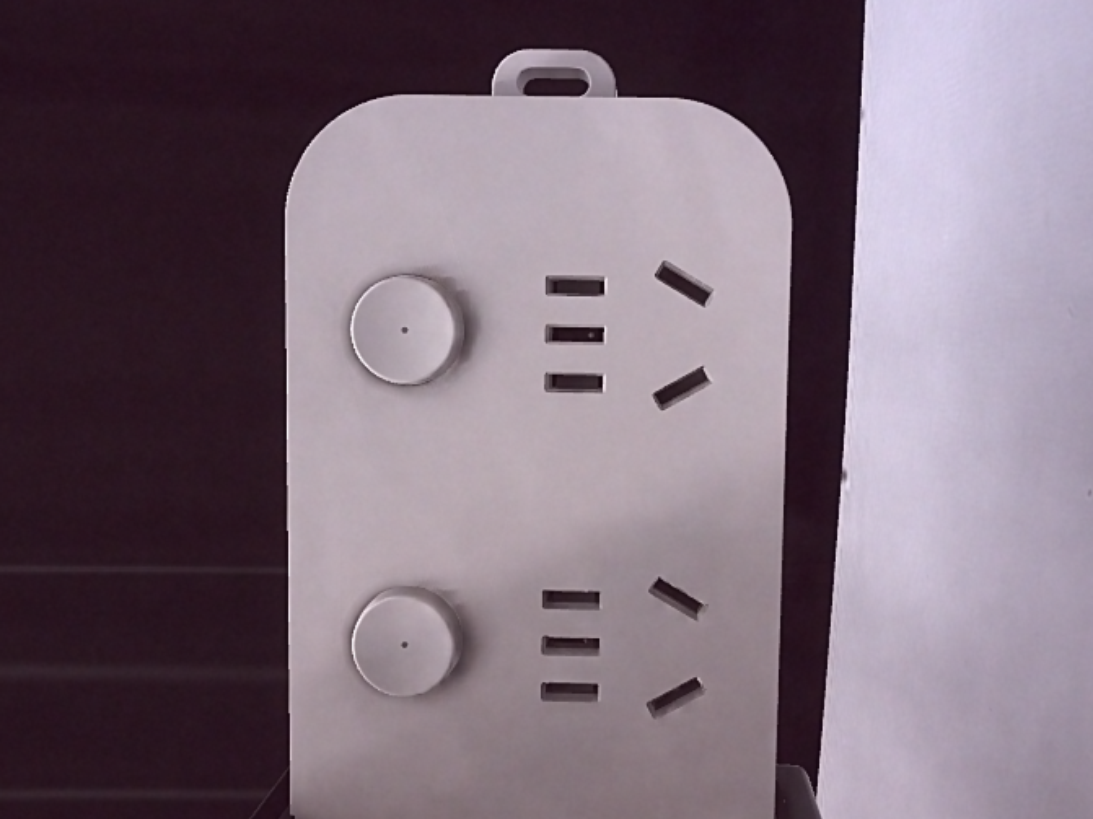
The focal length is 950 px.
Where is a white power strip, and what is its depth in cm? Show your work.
Location: (486, 700)
Edges: (287, 461), (785, 461)
Apparent span = 785 − 287 = 498 px
Actual span ≈ 6.6 cm
Depth = focal length × actual span ÷ apparent span = 950 × 6.6 ÷ 498 = 12.6 cm
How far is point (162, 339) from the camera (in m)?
1.235
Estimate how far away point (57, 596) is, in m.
1.299
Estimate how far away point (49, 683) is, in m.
1.347
